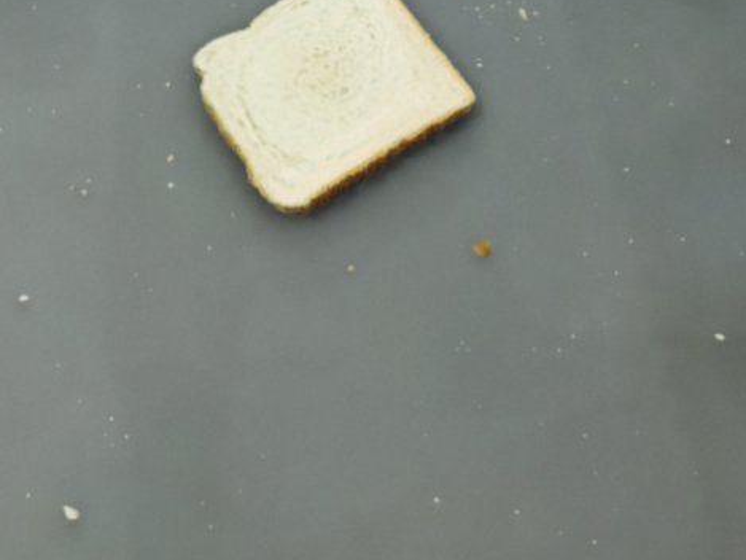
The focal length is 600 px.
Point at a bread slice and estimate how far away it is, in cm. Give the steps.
Pixel: (295, 72)
Edge pixels: (214, 123), (398, 11)
Span in the image = sqrt((398 - 214)**2 + (123 - 11)**2) = 215 px
True span ~ 10.4 cm
Depth = focal length * true span / span in the image = 600 * 10.4 / 215 = 29.0 cm
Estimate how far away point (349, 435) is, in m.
0.23
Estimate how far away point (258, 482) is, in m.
0.23
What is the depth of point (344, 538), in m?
0.22
